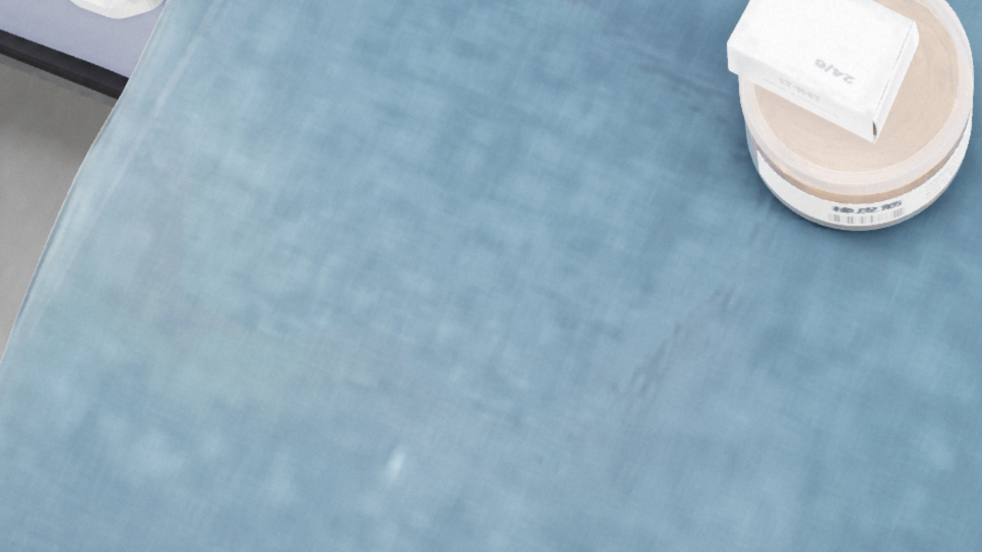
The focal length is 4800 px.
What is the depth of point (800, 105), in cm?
169.1
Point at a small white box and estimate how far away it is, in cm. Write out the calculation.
Pixel: (791, 48)
Edges: (746, 7), (900, 85)
Span in pixels = √((900 - 746)² + (85 - 7)²) = 173 px
Physical span ≈ 6.0 cm
Depth = focal length × physical span / span in pixels = 4800 × 6.0 / 173 = 166.5 cm
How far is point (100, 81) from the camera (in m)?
2.364
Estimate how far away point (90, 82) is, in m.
2.364
